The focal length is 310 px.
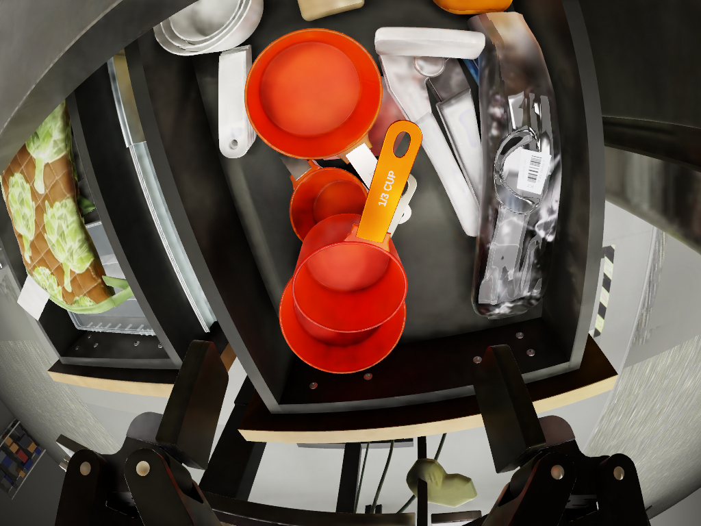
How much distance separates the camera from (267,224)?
0.827 feet

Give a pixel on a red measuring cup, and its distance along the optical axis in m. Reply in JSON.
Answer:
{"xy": [340, 274], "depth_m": 0.211}

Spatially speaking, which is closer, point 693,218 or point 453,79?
point 693,218

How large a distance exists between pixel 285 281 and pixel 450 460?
6.057ft

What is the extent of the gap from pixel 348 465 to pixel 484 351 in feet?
4.501

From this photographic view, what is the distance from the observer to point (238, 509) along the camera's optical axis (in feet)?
0.864

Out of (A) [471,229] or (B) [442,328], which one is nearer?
(A) [471,229]

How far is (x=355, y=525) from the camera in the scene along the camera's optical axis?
0.241 metres

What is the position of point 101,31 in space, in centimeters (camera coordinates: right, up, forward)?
(-11.8, 10.9, 8.6)

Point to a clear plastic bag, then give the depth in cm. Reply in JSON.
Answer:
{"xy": [511, 94], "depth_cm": 15.1}

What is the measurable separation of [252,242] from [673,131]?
1.087 feet

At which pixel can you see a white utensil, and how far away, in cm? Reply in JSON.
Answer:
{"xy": [428, 47], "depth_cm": 14.4}

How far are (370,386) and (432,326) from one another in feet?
0.264

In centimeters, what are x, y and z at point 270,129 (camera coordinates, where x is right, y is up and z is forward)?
(-5.0, 8.3, 18.0)

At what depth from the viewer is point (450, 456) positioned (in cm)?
153.2

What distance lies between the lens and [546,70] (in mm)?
144

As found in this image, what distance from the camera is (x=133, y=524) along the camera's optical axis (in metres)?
0.050

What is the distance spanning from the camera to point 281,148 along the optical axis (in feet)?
0.576

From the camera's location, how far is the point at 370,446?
1407 mm

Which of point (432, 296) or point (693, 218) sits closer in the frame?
point (693, 218)
